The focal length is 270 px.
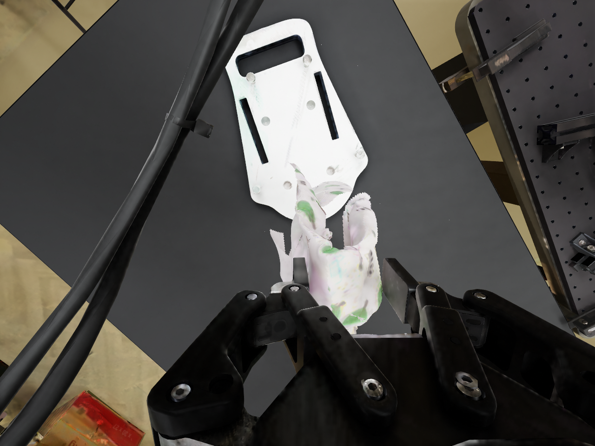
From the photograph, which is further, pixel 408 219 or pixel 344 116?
pixel 408 219

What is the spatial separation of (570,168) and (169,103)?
2.117ft

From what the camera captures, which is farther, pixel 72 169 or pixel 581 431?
pixel 72 169

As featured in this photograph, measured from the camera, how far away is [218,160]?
16.59 inches

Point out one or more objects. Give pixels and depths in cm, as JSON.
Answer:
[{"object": "white cloth", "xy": [351, 265], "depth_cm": 14.0}]

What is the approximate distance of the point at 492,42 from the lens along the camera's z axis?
0.383 metres

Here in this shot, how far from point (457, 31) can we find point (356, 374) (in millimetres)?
531

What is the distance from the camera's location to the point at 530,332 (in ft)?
0.308

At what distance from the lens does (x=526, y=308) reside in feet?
1.676

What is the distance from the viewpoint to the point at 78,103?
394 millimetres

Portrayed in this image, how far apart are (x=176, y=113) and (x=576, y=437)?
0.398 feet

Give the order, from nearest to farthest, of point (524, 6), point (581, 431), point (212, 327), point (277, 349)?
point (581, 431) < point (212, 327) < point (524, 6) < point (277, 349)

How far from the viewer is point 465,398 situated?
0.207 feet

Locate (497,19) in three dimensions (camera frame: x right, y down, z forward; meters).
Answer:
(0.281, -0.287, 0.375)

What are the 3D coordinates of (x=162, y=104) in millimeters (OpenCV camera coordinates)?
(-202, -177, 398)

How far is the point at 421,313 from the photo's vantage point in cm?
10.4

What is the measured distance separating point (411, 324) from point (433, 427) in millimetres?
69

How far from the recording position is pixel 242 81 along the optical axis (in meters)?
0.374
